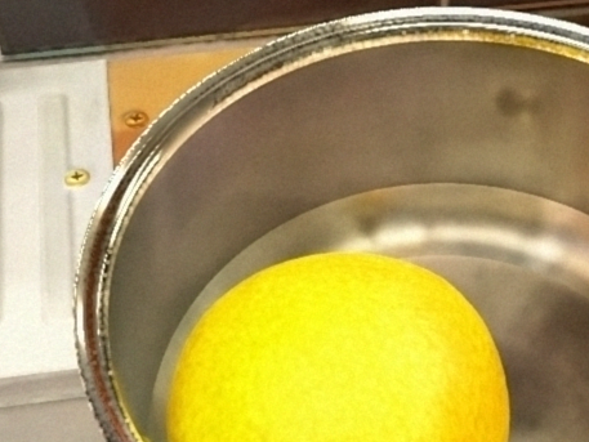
the point at <315, 251> depth estimate - 30 centimeters
the point at <297, 204> camera depth - 29 centimeters
closer to camera (the point at <423, 383> vs the point at <459, 114>) - the point at <423, 383>
